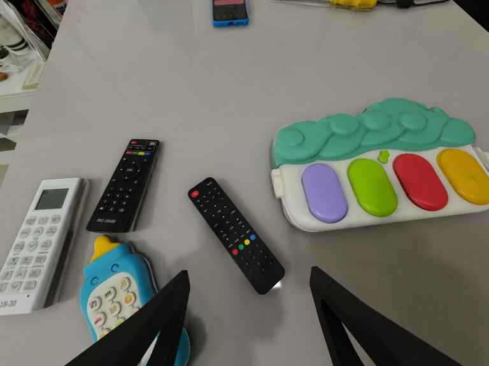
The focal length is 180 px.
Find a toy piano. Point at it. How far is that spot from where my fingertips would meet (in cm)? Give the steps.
Where the fingertips would meet: pixel (249, 276), depth ≈ 10.1 cm
Toy piano: pixel (382, 141), depth ≈ 24.2 cm
Ahead = object depth - fingertip depth = 24.2 - 10.1 = 14.1 cm
Right of the fingertips ≈ 18.5 cm
Down from the fingertips ≈ -11.0 cm
Straight-line distance = √(ahead² + right² + down²) = √(14.1² + 18.5² + (-11.0)²) = 25.7 cm
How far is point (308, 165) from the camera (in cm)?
23.3
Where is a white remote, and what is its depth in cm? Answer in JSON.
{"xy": [43, 267], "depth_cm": 19.4}
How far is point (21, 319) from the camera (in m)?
0.200
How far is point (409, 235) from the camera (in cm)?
22.8
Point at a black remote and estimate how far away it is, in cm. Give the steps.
Pixel: (251, 254)
Edges: (200, 182), (274, 285)
Apparent size = √((274 - 200)² + (285 - 182)²) = 127 px
Physical size ≈ 15.1 cm
Depth = focal length × physical size / apparent size = 180 × 15.1 / 127 = 21.4 cm
